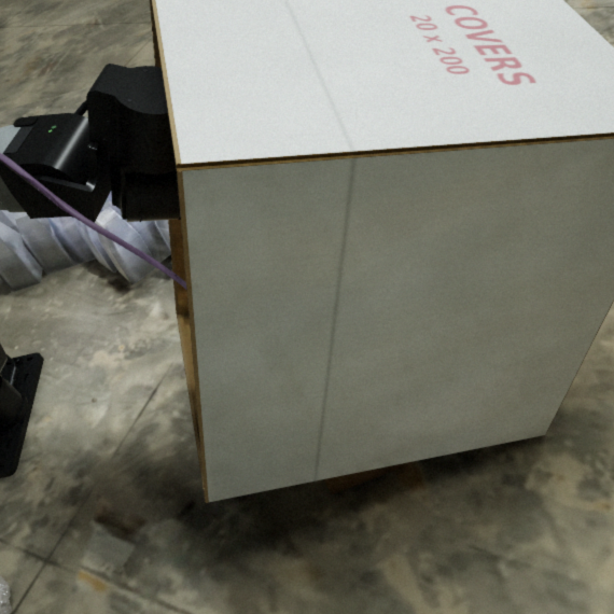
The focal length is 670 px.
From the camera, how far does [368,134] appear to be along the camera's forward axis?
1.415 ft

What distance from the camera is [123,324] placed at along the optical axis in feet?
3.38

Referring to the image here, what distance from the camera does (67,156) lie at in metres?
0.53

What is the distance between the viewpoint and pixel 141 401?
0.92m

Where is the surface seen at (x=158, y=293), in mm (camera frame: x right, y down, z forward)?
(-233, -21, 1055)

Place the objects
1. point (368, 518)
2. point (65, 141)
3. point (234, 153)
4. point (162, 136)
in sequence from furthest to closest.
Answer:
point (368, 518)
point (65, 141)
point (162, 136)
point (234, 153)

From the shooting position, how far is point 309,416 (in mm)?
596

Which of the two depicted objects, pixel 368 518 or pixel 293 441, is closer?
pixel 293 441

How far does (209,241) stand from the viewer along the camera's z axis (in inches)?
17.03

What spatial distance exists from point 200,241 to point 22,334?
755mm

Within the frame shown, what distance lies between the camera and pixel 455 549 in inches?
27.26

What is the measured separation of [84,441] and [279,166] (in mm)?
630

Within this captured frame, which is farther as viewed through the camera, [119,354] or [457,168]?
[119,354]

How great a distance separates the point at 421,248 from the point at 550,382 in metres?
0.27

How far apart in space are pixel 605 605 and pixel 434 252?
390mm

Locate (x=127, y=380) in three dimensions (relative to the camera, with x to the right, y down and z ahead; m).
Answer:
(-0.254, 0.104, 0.954)

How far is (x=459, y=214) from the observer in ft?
1.56

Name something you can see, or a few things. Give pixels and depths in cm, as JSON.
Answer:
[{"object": "large open cardboard box", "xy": [485, 150], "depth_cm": 44.0}]
